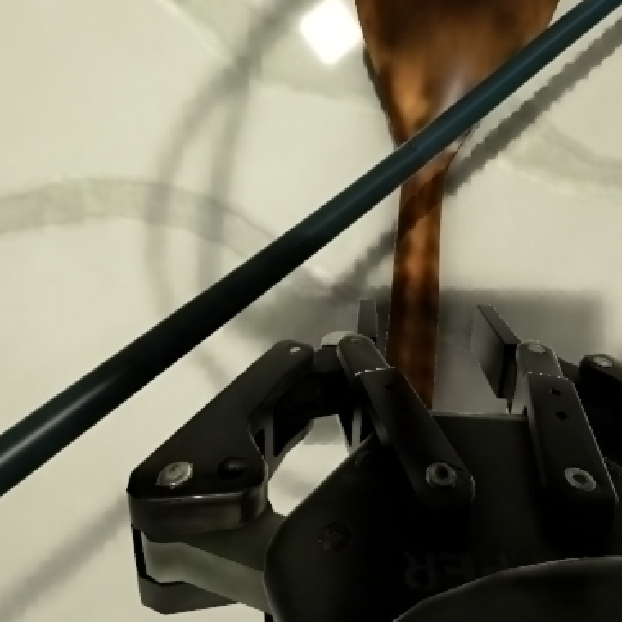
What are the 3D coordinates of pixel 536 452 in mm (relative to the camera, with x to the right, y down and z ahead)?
(48, 28, 80)

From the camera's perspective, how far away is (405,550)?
2.68 inches

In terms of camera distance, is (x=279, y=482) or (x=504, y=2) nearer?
(x=504, y=2)

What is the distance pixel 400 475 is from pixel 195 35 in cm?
18.0

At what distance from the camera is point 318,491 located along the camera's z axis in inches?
3.15

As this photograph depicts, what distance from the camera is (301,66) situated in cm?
15.2

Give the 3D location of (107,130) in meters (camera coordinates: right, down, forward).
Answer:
(-0.086, -0.083, 0.175)

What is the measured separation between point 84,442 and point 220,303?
0.19 metres

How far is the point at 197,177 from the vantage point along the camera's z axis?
6.95 inches

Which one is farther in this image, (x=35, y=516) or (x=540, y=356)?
(x=35, y=516)

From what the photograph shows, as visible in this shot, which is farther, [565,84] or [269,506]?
[565,84]

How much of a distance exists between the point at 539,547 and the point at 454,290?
12.7 cm

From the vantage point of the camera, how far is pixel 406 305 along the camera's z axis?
0.17 m

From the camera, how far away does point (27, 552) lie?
0.26 meters

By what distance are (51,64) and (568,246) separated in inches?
9.62

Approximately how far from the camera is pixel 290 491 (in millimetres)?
231

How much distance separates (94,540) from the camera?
257 millimetres

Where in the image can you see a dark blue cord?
(297, 246)
